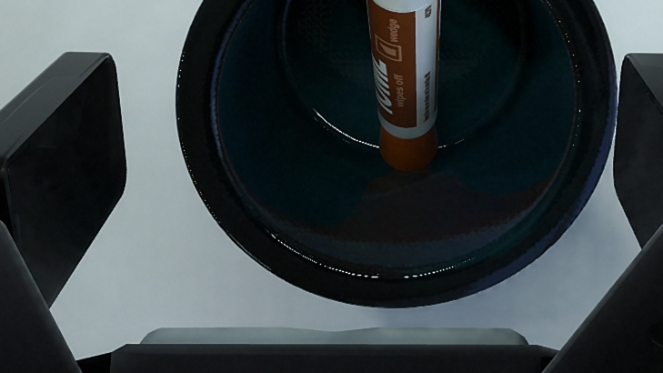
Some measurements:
Question: Would the tool's pointing direction hit within 1.2 cm of the marker near (408, 64)? Yes or no?
Answer: no

Question: The point at (12, 54): still ahead of the fingertips after they advance 8 cm in the direction they face? Yes or no?
Answer: yes

Question: how much to nudge the hand left or right for the point at (12, 54)
In cm, please.
Answer: 12.7 to the left

Question: How far does the TCP still need to travel forward to reach the level of the marker near (408, 64)? In cm, please. Number only.
Answer: 8.0

